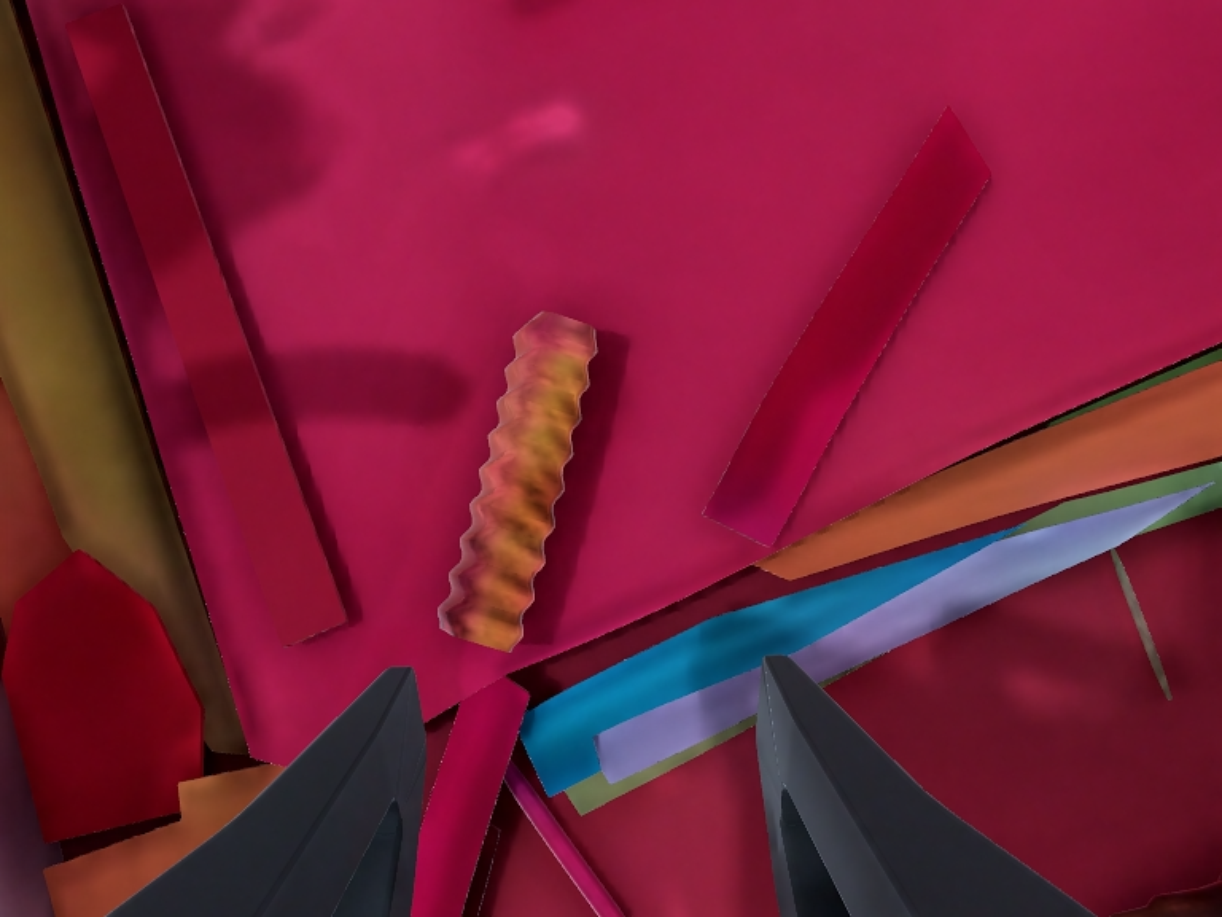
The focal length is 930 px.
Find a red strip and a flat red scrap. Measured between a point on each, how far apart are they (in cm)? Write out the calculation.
Red strip: pixel (226, 373), depth ≈ 18.0 cm
Flat red scrap: pixel (112, 764), depth ≈ 17.5 cm
Gap in the image plane ≈ 7.7 cm
Depth gap = 18.0 - 17.5 = 0.5 cm
Distance = sqrt(gap in the image plane^2 + depth gap^2) = sqrt(7.7^2 + 0.5^2) = 7.7 cm
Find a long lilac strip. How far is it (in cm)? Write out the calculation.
Location: (941, 597)
Edge pixels: (989, 545), (1011, 593)
Size in the image = sqrt((1011 - 989)^2 + (593 - 545)^2) = 53 px
Real size ≈ 1.0 cm
Depth = focal length * real size / size in the image = 930 * 1.0 / 53 = 17.5 cm
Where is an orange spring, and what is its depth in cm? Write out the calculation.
Location: (492, 615)
Edge pixels: (475, 643), (565, 316)
Size in the image = sqrt((565 - 475)^2 + (643 - 316)^2) = 339 px
Real size ≈ 6.1 cm
Depth = focal length * real size / size in the image = 930 * 6.1 / 339 = 16.7 cm
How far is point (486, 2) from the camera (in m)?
0.200
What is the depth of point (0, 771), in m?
0.168
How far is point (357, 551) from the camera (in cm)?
17.8
